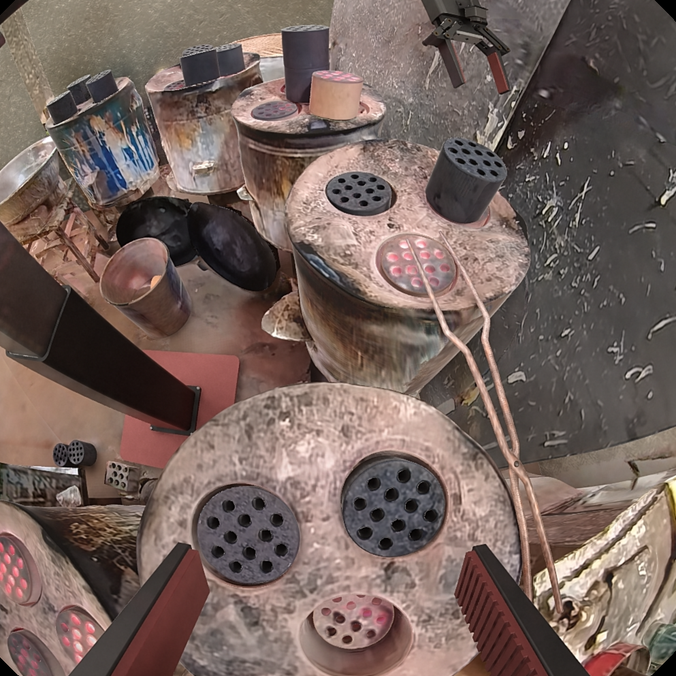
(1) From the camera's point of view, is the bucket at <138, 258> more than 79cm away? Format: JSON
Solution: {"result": true}
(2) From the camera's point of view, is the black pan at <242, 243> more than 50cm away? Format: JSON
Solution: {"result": true}
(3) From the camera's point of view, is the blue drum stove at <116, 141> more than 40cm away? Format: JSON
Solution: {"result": true}
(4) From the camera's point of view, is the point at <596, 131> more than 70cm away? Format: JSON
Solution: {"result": false}
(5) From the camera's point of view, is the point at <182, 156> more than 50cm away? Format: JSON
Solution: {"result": true}
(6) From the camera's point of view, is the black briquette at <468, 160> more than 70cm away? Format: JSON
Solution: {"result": false}
